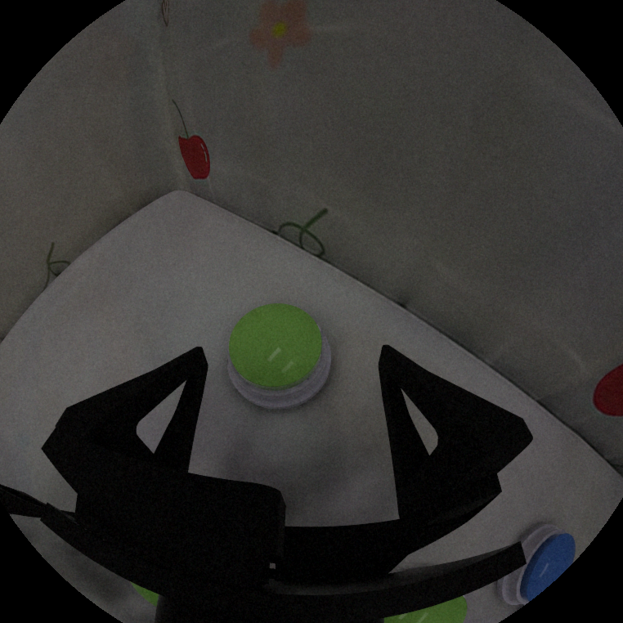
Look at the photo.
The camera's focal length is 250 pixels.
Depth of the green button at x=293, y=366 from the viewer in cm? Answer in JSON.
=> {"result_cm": 16.7}
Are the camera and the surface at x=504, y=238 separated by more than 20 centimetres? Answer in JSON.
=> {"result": false}
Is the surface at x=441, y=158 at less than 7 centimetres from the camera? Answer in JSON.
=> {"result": false}
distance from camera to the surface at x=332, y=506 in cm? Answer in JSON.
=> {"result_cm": 14.2}
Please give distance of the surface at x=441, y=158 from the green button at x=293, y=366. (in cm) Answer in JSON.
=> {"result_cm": 17.2}
